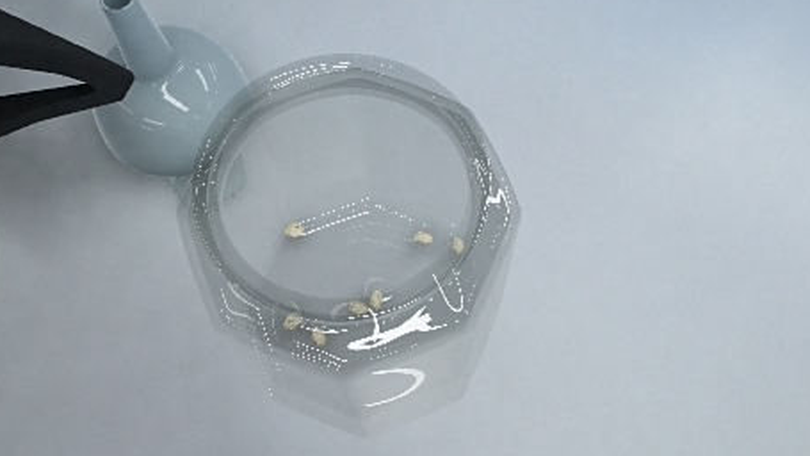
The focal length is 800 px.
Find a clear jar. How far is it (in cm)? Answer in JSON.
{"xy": [319, 123], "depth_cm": 32.5}
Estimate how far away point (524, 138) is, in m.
0.426
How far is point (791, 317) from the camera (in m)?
0.397
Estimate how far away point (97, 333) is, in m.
0.377
